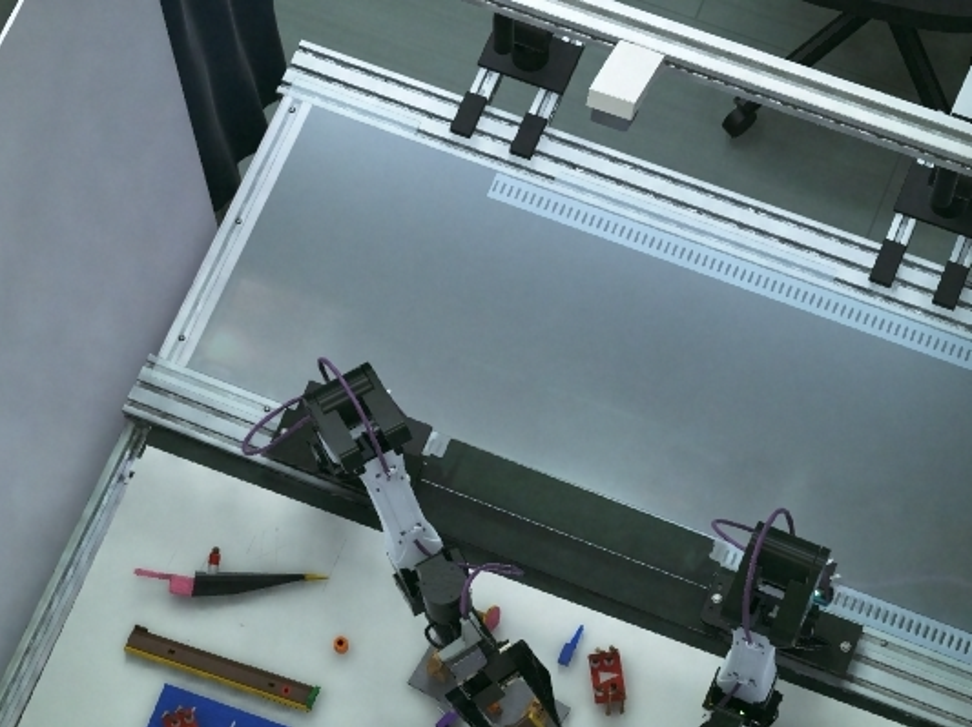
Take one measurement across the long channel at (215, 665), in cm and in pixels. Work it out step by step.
True span ~ 26.3 cm
Opposite edges: (129, 637), (315, 699)
Span in the image = sqrt((315 - 129)**2 + (699 - 637)**2) = 196 px
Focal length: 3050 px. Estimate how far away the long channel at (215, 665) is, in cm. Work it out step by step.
Distance = focal length * true span / span in the image = 3050 * 26.3 / 196 = 409.3 cm
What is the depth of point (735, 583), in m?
3.567
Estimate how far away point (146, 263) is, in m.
4.002
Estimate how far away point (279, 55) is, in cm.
442.3
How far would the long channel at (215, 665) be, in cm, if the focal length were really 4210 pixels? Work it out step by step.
Distance = focal length * true span / span in the image = 4210 * 26.3 / 196 = 564.9 cm
